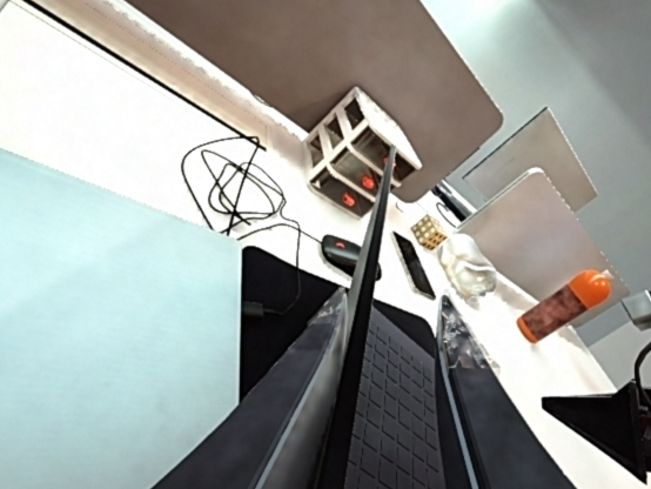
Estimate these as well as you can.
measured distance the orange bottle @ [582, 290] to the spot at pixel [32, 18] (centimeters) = 115
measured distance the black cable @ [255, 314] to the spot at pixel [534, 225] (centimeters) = 97
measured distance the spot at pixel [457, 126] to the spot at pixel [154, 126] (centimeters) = 58
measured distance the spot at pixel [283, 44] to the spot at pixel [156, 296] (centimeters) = 48
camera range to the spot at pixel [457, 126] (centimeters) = 73
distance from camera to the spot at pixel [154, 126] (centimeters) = 45
